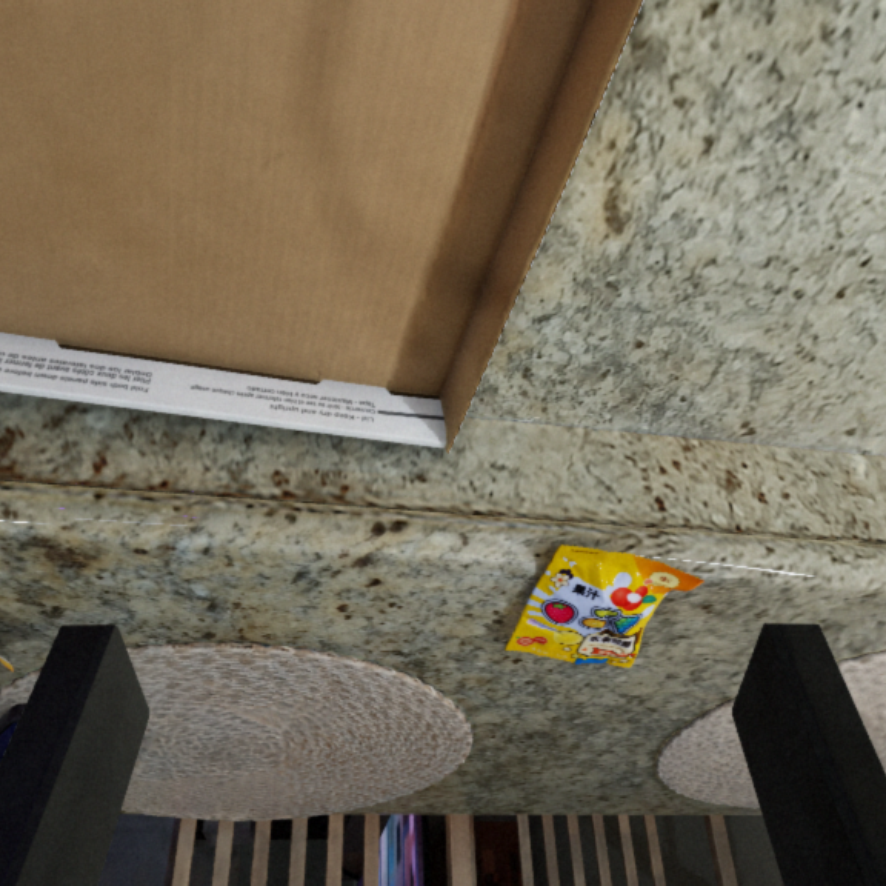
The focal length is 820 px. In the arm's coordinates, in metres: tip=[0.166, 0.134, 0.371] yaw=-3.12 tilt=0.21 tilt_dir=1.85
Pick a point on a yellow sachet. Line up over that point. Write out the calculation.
Yellow sachet: at (617, 596)
Where the gripper would land: above the image
Gap right in the image ≈ 0.113 m
Gap up in the image ≈ -0.315 m
Image right, in the arm's axes = (cos(yaw), sin(yaw)) = (cos(-3.12), sin(-3.12)) = (-1.000, -0.022)
Image up, in the arm's axes = (-sin(yaw), cos(yaw)) = (0.022, -1.000)
Move = gap right * image right + gap up * image up = 0.113 * (-1.000, -0.022) + (-0.315) * (0.022, -1.000) = (-0.120, 0.313) m
New position = tip + move = (0.166, 0.134) + (-0.120, 0.313) = (0.046, 0.447) m
Distance to move = sqrt((-0.120)^2 + 0.313^2) = 0.335 m
Lined up before the move (within 0.02 m)? 0.335 >= 0.02, so no
